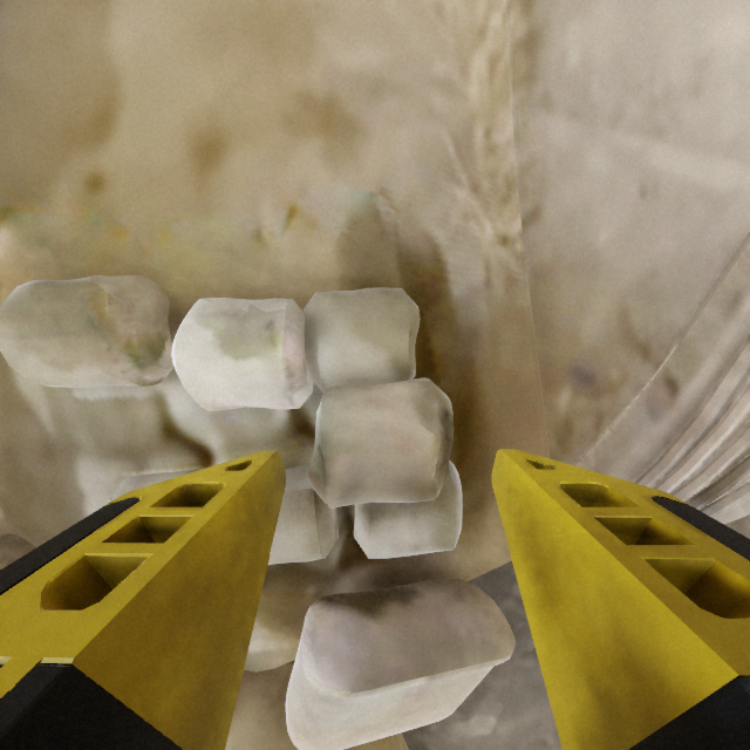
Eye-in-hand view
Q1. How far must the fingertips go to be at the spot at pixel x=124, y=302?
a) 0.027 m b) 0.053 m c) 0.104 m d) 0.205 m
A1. c

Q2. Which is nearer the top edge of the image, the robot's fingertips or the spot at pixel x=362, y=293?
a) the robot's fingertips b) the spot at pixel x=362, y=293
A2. b

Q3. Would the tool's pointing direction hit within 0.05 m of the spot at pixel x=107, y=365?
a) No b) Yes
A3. a

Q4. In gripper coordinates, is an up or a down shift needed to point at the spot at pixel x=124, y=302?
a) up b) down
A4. a

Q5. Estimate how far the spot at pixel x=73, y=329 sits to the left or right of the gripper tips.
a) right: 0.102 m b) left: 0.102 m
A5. b

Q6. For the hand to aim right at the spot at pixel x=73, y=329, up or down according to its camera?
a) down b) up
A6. b

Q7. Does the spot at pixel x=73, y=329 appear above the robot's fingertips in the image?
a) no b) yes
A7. b

